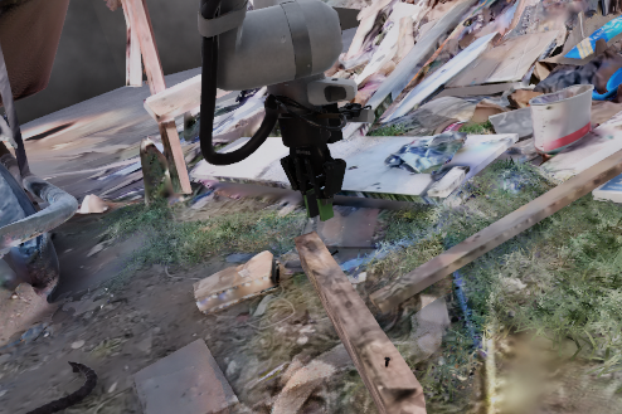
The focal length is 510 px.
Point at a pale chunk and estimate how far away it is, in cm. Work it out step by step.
Pixel: (226, 281)
Opposite edges: (195, 294), (276, 265)
Apparent span = √((276 − 195)² + (294 − 265)²) = 86 px
Actual span ≈ 14.2 cm
Depth = focal length × actual span / apparent span = 510 × 14.2 / 86 = 84.2 cm
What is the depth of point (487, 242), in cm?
68.5
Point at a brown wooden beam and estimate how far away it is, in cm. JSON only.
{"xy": [398, 378], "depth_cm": 49.4}
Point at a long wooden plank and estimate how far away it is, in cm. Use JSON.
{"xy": [471, 251], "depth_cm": 68.3}
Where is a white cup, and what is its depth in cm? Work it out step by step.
Pixel: (565, 106)
Opposite edges: (531, 123), (590, 117)
Apparent span = √((590 − 531)² + (123 − 117)²) = 59 px
Actual span ≈ 9.0 cm
Depth = focal length × actual span / apparent span = 510 × 9.0 / 59 = 77.8 cm
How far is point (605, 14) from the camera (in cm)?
108.2
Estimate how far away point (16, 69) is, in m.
1.01
